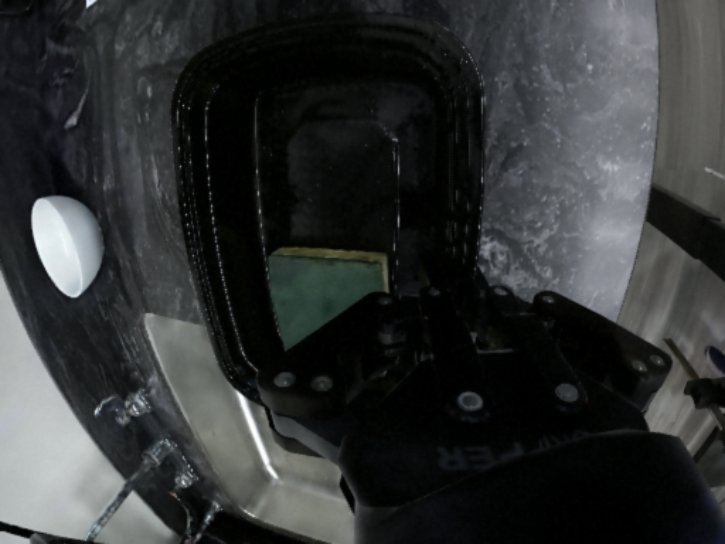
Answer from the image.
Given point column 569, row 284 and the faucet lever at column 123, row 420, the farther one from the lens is the faucet lever at column 123, row 420.
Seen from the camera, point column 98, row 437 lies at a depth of 0.390 meters.
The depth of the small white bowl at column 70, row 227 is 0.257 meters.
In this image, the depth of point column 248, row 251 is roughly 0.215 meters.
